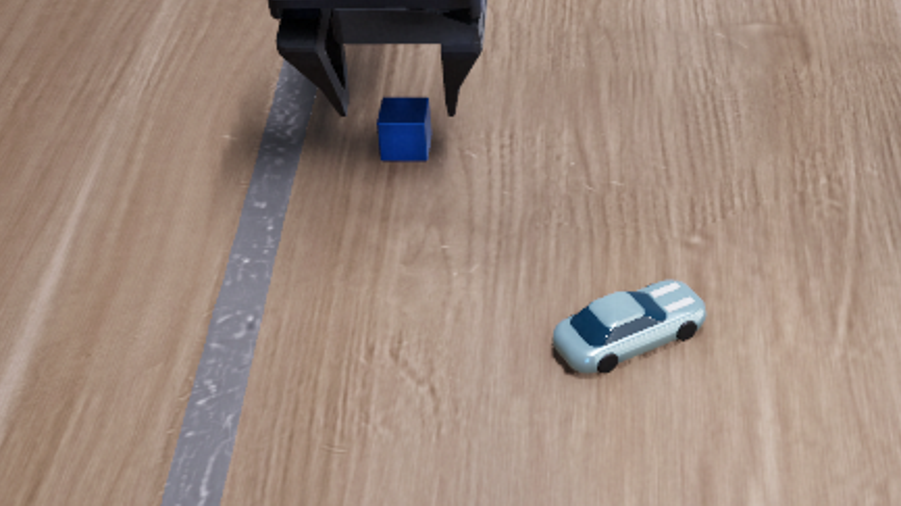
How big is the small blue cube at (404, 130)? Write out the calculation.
Physical size ≈ 3.4 cm
Opposite edges: (404, 97), (404, 162)
Size in pixels = 162 − 97 = 65 px
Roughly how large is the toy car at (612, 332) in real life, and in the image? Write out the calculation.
Physical size ≈ 7.2 cm
Opposite edges: (560, 354), (698, 296)
Size in pixels = √((698 − 560)² + (354 − 296)²) = 150 px
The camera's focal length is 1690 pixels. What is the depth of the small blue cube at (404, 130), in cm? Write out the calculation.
Depth = focal length × physical size / size in pixels = 1690 × 3.4 / 65 = 88.4 cm
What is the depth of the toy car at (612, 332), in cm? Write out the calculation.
Depth = focal length × physical size / size in pixels = 1690 × 7.2 / 150 = 81.1 cm
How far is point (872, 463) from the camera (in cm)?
70.8
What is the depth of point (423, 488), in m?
0.704
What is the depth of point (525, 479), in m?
0.706
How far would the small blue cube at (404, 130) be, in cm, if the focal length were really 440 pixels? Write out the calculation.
Depth = focal length × physical size / size in pixels = 440 × 3.4 / 65 = 23.0 cm
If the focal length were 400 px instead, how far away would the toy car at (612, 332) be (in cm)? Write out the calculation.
Depth = focal length × physical size / size in pixels = 400 × 7.2 / 150 = 19.2 cm
